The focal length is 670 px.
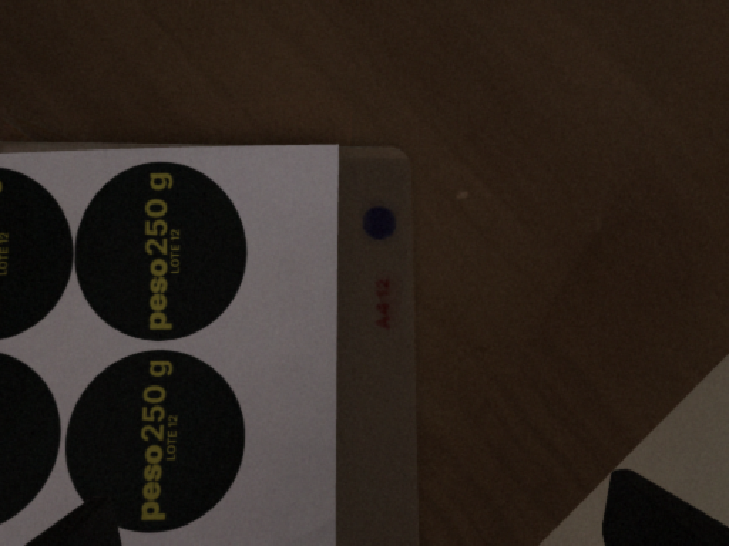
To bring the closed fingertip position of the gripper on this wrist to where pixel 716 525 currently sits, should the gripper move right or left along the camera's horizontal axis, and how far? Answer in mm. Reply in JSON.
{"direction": "right", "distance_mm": 46}

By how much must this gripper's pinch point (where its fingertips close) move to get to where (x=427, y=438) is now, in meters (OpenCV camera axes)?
(0.023, 0.019, 0.128)

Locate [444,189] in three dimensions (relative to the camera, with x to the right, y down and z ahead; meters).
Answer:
(0.031, -0.033, 0.262)

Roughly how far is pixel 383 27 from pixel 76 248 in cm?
14.9

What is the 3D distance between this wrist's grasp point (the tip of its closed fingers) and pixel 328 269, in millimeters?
132

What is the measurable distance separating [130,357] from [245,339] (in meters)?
0.04

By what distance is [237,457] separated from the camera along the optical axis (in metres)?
0.23

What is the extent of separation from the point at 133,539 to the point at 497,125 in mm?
203

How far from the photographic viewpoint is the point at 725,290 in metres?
0.26

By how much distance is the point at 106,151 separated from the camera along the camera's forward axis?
0.23 meters

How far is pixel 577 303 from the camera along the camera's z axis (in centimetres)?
25.5

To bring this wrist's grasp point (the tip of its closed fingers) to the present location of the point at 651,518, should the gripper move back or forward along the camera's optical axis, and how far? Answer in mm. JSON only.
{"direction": "back", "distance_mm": 17}

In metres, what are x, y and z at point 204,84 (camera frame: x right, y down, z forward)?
(-0.063, -0.075, 0.265)

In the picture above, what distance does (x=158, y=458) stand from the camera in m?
0.23

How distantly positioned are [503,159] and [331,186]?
7.5cm

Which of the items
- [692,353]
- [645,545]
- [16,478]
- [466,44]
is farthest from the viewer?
[466,44]

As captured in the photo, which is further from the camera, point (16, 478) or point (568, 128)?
point (568, 128)

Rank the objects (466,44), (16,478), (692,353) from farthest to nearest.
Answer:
1. (466,44)
2. (692,353)
3. (16,478)

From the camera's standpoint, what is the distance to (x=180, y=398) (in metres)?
0.23

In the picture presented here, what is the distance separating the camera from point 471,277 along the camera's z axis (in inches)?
10.02

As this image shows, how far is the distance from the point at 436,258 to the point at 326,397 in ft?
0.22

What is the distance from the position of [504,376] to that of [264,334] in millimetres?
89

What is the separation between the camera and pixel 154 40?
26.8cm

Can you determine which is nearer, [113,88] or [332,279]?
[332,279]

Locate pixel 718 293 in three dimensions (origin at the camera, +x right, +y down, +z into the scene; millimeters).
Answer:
(137, 8, 259)

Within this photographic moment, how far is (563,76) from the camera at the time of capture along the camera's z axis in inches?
10.87
